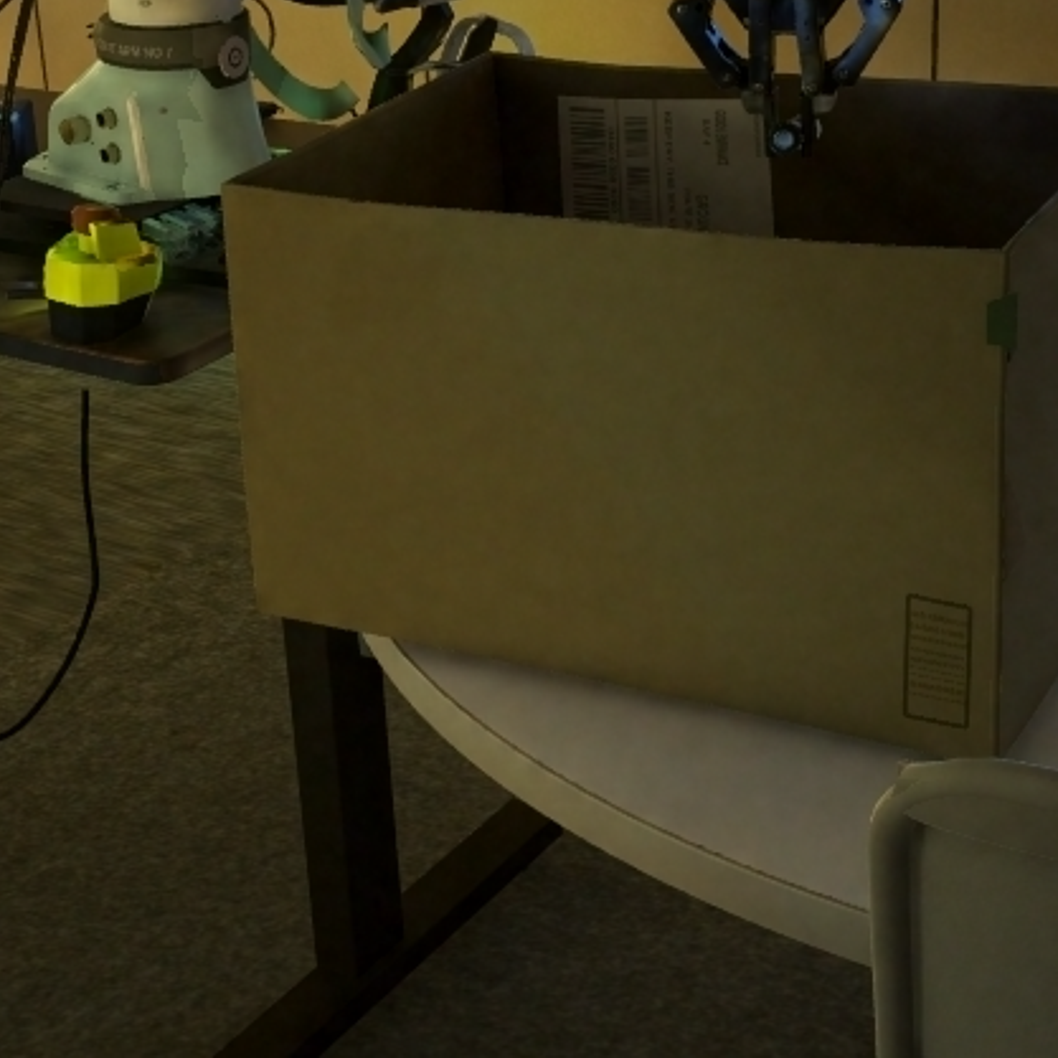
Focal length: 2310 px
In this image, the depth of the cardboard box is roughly 1.1 metres.
